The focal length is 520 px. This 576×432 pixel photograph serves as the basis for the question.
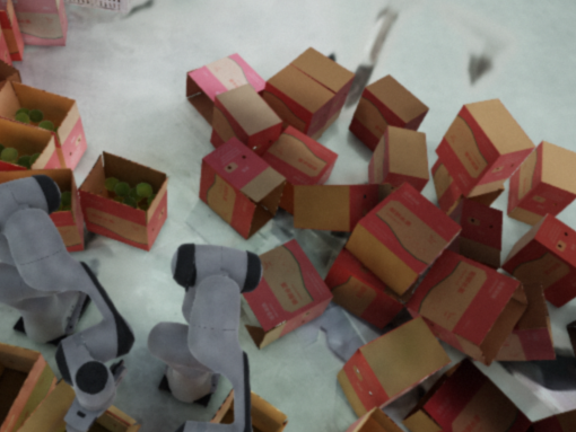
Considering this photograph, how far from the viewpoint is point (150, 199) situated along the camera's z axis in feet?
6.245

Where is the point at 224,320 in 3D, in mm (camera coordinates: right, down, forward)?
(-137, 226, 1119)

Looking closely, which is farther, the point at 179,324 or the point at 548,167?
the point at 548,167

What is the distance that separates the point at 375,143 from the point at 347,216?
28.12 inches

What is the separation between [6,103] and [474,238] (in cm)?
185.7

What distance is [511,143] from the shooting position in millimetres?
1886

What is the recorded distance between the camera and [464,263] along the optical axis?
5.761 ft

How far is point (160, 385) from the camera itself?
1.698 m

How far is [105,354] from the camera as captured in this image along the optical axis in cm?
124.5

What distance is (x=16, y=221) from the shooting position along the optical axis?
44.70 inches

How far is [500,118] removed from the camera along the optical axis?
1.951m

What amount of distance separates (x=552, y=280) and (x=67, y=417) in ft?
5.982

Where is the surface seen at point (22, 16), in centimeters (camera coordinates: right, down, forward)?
(-120.1, -90.3, 230.1)

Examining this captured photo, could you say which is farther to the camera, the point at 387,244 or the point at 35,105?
the point at 35,105

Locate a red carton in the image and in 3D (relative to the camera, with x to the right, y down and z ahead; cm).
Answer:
[453,421], at (52.8, 65.5, 166.9)

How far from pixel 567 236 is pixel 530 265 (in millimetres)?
183

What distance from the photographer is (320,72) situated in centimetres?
228.7

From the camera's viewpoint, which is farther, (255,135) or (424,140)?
(424,140)
